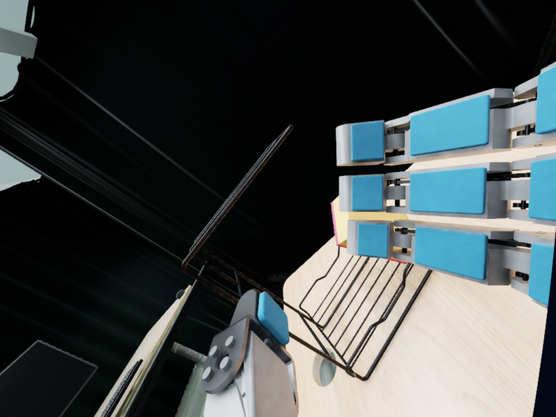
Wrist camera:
How much farther from the viewer is the spot at (355, 105) than the spot at (474, 372), in m? Reply in plain English.
The front-to-back separation from the spot at (474, 372) back to the spot at (355, 105) is 1.057 meters.
Tell me the distance from the viewpoint to the spot at (278, 187). Answer in m. Reply in plain English.
From the lens, the spot at (278, 187) is about 1.451 meters away.
What depth does the camera see the black wire rack @ (293, 336) at, in m? Reply in plain English.
The picture puts the black wire rack @ (293, 336) at a depth of 0.222 meters.
Estimate depth: the spot at (222, 280). Answer in m. Reply in plain English.
The depth of the spot at (222, 280) is 1.449 meters.
What's the distance to the spot at (184, 268) from the camera position, in m? Reply in plain English.
The depth of the spot at (184, 268) is 0.187 meters.
depth check: the spot at (364, 179) beyond the spot at (304, 255)? Write 1 for yes and 0 for no.
0
How far is the black wire rack @ (293, 336) from the spot at (304, 255), in m? Reply in plain English.
The distance of the black wire rack @ (293, 336) from the spot at (304, 255) is about 1.484 meters.
